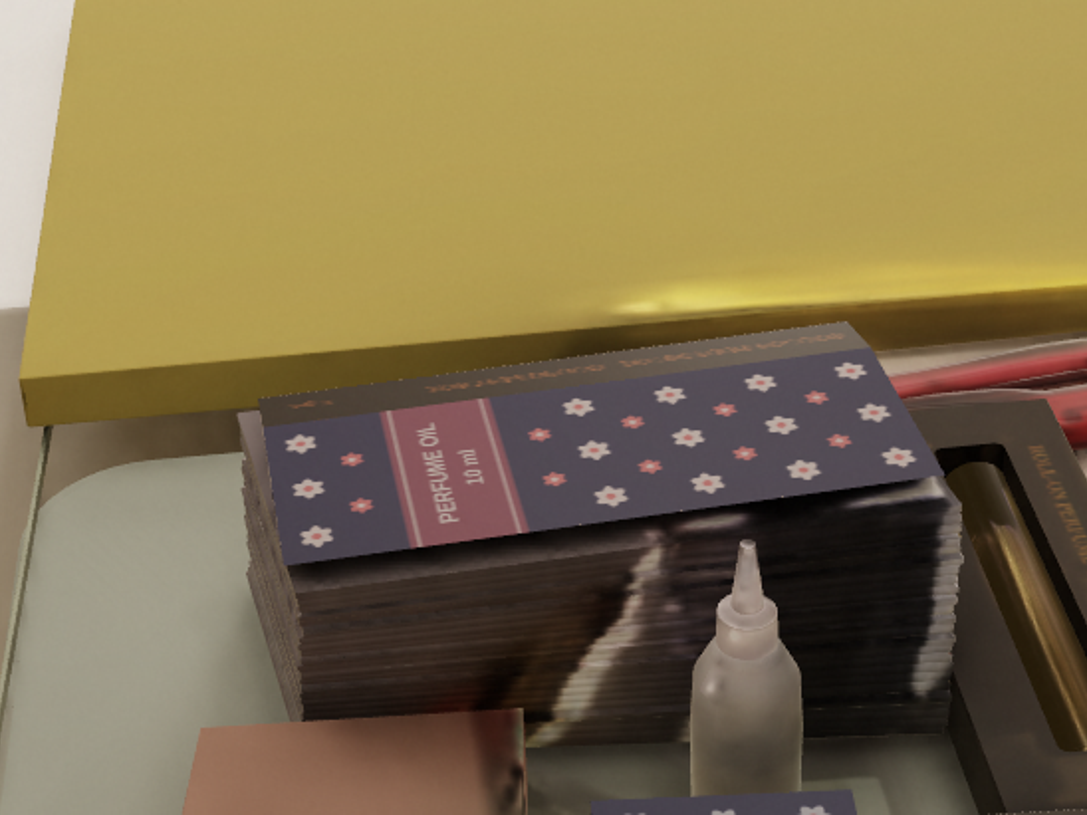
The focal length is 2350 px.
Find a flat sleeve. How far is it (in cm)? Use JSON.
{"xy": [792, 393], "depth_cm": 61.3}
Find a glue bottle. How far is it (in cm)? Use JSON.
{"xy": [760, 748], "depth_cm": 56.6}
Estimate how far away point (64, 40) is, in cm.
102.2
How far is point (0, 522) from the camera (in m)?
0.875
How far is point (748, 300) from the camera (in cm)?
76.2
